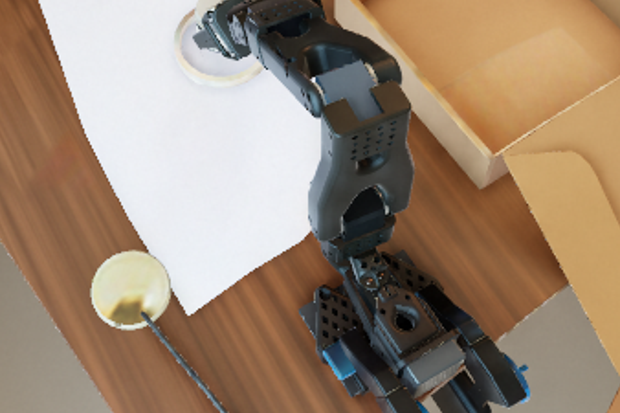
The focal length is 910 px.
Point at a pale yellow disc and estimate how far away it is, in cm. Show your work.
Pixel: (118, 285)
Edges: (91, 290), (170, 290)
Size in pixels = 170 - 91 = 79 px
Physical size ≈ 6.5 cm
Depth = focal length × physical size / size in pixels = 910 × 6.5 / 79 = 74.9 cm
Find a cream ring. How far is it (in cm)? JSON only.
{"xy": [186, 21], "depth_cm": 85.5}
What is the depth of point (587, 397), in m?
1.40
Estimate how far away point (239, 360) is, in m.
0.71
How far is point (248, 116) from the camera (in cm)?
81.5
